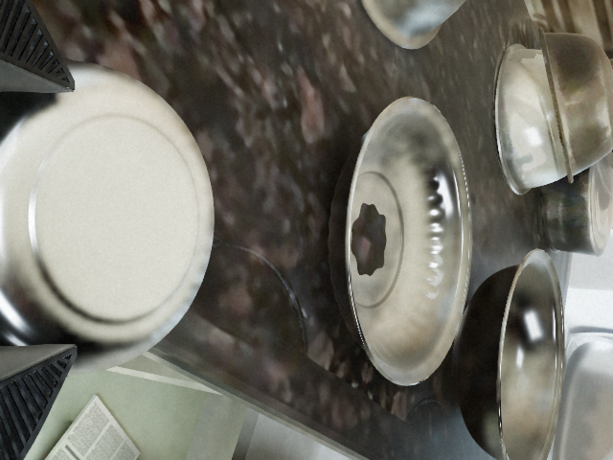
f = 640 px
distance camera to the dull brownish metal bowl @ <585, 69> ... 23 inches.
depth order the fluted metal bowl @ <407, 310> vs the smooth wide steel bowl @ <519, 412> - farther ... The smooth wide steel bowl.
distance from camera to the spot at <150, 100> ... 8 inches.
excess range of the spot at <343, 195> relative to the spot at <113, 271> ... 5 inches.
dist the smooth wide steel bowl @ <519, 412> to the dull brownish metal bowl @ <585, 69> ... 13 inches.
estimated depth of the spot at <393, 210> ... 17 inches.
